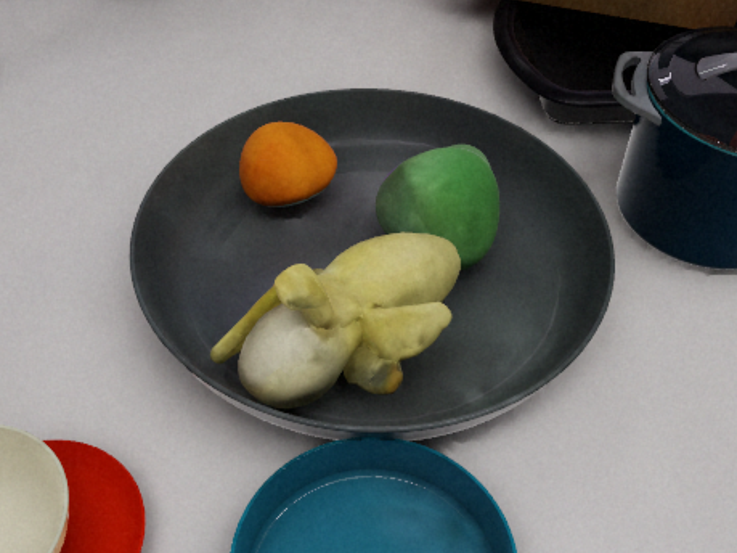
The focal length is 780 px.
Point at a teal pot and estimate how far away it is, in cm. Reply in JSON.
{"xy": [694, 211], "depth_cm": 41.8}
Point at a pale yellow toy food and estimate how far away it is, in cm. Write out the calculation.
Position in the image: (371, 286)
Endpoints: (271, 405), (426, 234)
Apparent size = √((426 - 271)² + (405 - 234)²) = 231 px
Actual size ≈ 11.0 cm
Depth = focal length × actual size / apparent size = 780 × 11.0 / 231 = 37.1 cm
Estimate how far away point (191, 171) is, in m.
0.452
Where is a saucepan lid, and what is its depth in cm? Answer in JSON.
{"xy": [720, 87], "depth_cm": 40.5}
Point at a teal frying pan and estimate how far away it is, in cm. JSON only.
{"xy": [413, 550], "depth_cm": 33.5}
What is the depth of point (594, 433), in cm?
37.8
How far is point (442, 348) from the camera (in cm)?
40.1
